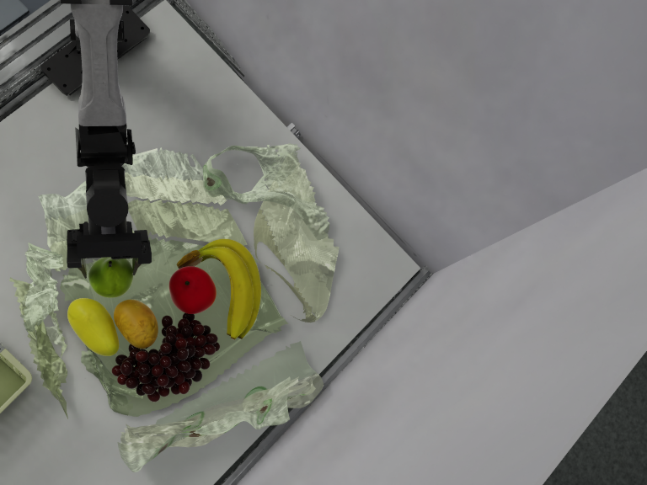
<question>How far off is the yellow mango at (103, 338) from whoever took this picture, in metres? A rough figure will do.</question>
<answer>about 1.3 m</answer>
<question>Give me the depth of the green pear at (109, 273). In metres, please. A rough figure will do.</question>
<answer>about 1.3 m</answer>
<question>Give me the depth of the pale green plastic bag at (169, 219). In metres, please. A rough figure will do.</question>
<answer>about 1.4 m</answer>
<question>Estimate how far from the lens the spot at (439, 191) is. In metres, please. A rough figure will do.</question>
<answer>about 1.3 m</answer>
<question>Which is further off, the spot at (100, 117) or the spot at (5, 54)?</question>
<answer>the spot at (5, 54)</answer>
<question>How much further from the lens than the spot at (430, 69) is the red apple at (190, 285), in metres? A rough figure will do.</question>
<answer>about 0.2 m</answer>
<question>Camera-to-spot at (332, 207) range, in metres? A rough figure will do.</question>
<answer>about 1.5 m</answer>
<question>Based on this photo, what's the distance between the yellow mango at (103, 338) and the green pear at (109, 273), in metres? A rough figure will do.</question>
<answer>about 0.1 m</answer>
